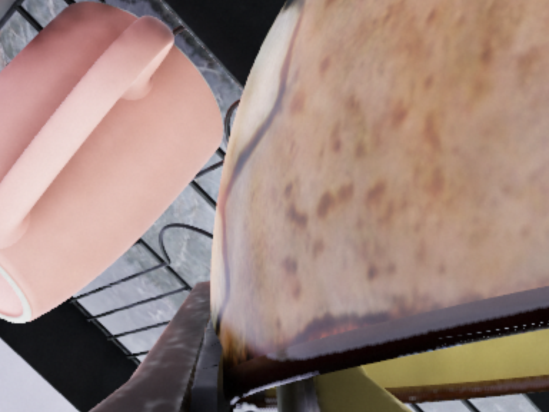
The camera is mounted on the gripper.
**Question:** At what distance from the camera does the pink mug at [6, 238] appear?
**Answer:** Its depth is about 35.9 cm.

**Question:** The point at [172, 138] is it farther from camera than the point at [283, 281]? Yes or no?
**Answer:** Yes

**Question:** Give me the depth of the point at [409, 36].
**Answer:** Roughly 9.4 cm from the viewpoint.

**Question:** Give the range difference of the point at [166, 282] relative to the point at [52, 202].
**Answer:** About 27.3 cm further away.

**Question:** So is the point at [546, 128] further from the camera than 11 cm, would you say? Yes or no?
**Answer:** No

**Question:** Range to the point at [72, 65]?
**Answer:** It's 38.3 cm away.

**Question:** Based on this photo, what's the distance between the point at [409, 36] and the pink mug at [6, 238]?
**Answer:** That's roughly 28.5 cm.

